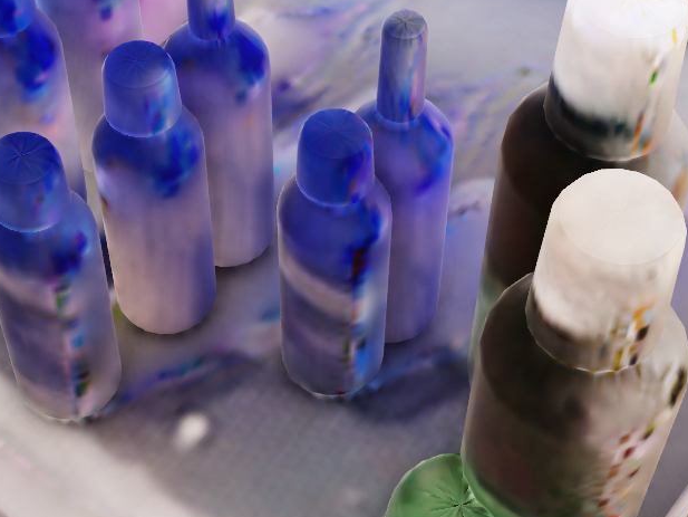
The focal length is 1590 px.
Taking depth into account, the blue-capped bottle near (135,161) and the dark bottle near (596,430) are 11.4 centimetres apart.
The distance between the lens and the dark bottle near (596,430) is 27.8 centimetres.
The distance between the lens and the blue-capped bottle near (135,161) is 33.1 centimetres.
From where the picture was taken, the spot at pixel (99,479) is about 35.8 centimetres away.
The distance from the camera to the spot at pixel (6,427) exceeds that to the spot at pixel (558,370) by 8.9 centimetres.
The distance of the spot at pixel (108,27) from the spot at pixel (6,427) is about 9.5 centimetres.
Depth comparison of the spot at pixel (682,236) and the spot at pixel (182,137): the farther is the spot at pixel (182,137).
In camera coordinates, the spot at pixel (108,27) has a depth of 36.5 centimetres.
